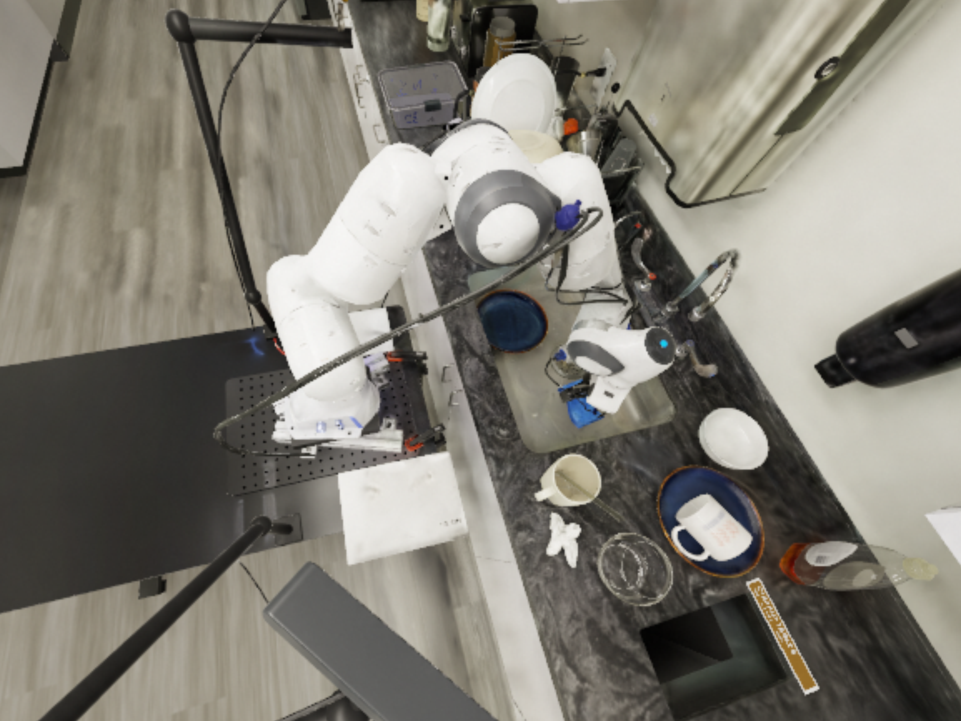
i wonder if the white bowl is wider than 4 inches yes
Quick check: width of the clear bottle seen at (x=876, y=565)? 3.4 inches
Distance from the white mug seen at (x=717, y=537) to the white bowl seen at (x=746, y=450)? 10.1 inches
